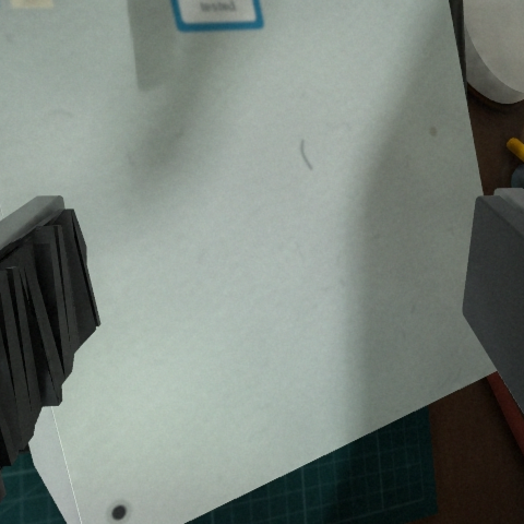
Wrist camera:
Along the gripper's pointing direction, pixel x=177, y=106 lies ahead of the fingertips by 7.5 cm.
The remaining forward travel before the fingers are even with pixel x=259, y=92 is 8.9 cm.
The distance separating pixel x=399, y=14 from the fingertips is 13.7 cm.
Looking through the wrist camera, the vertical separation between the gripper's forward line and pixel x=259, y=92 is 1.3 cm up.
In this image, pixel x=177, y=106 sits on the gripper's left.
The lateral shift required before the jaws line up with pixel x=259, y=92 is 0.5 cm left.
